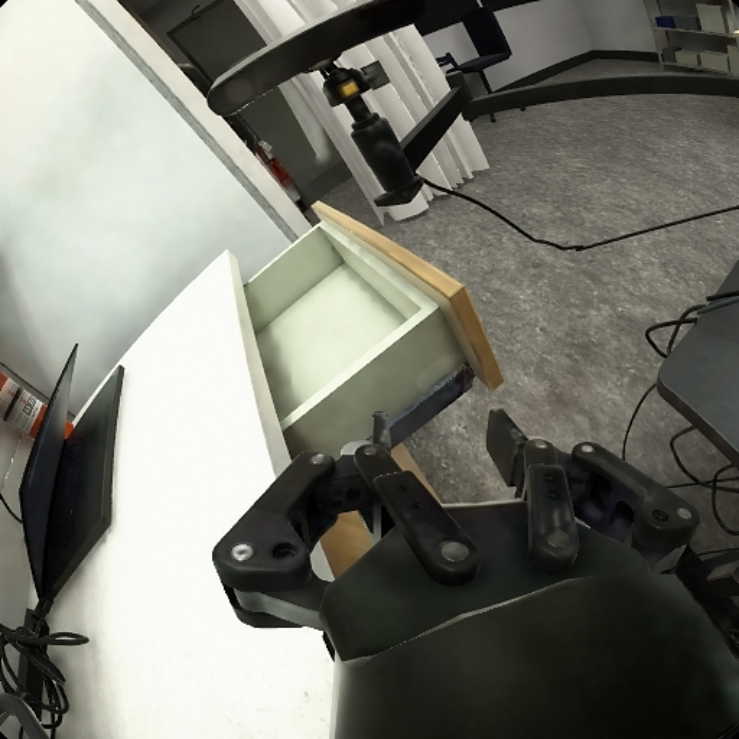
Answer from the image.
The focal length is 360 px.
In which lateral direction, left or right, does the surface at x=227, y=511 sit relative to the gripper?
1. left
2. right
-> 1.
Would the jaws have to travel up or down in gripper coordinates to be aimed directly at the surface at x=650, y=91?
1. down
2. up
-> 2.
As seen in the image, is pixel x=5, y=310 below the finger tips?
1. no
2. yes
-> 1.
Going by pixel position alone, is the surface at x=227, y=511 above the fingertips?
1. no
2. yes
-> 1.
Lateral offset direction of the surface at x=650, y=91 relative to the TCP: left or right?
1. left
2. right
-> 2.
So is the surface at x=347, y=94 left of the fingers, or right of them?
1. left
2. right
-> 1.
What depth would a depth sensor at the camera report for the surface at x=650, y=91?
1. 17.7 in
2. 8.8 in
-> 2.
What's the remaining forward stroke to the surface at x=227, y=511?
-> 0.7 in
